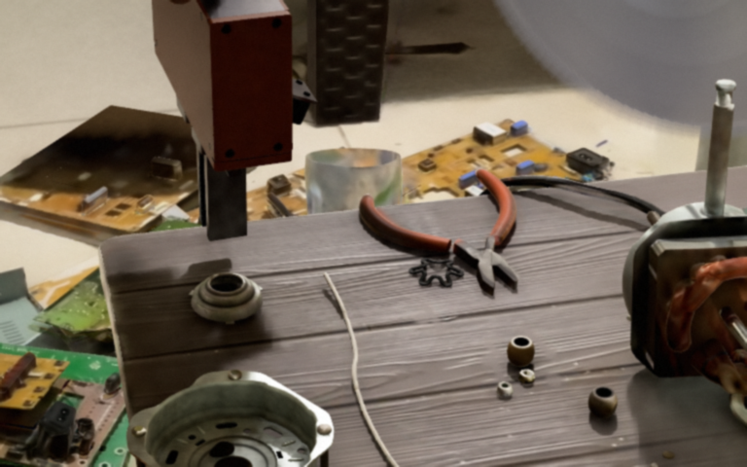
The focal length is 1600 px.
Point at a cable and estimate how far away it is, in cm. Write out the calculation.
Pixel: (525, 178)
Edges: (508, 177), (655, 205)
Apparent size = √((655 − 508)² + (205 − 177)²) = 150 px
Actual size ≈ 10.0 cm
Depth = focal length × actual size / apparent size = 1600 × 10.0 / 150 = 106.7 cm
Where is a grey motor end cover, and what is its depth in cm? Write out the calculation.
Pixel: (228, 399)
Edges: (131, 418), (330, 418)
Apparent size = 330 − 131 = 199 px
Actual size ≈ 9.9 cm
Depth = focal length × actual size / apparent size = 1600 × 9.9 / 199 = 79.6 cm
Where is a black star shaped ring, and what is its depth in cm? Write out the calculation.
Pixel: (448, 263)
Edges: (408, 271), (463, 273)
Apparent size = √((463 − 408)² + (273 − 271)²) = 55 px
Actual size ≈ 3.3 cm
Depth = focal length × actual size / apparent size = 1600 × 3.3 / 55 = 96.0 cm
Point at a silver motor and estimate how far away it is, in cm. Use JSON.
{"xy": [676, 337], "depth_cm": 83.4}
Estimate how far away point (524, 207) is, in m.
1.040
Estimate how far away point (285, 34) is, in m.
0.832
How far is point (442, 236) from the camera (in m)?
1.008
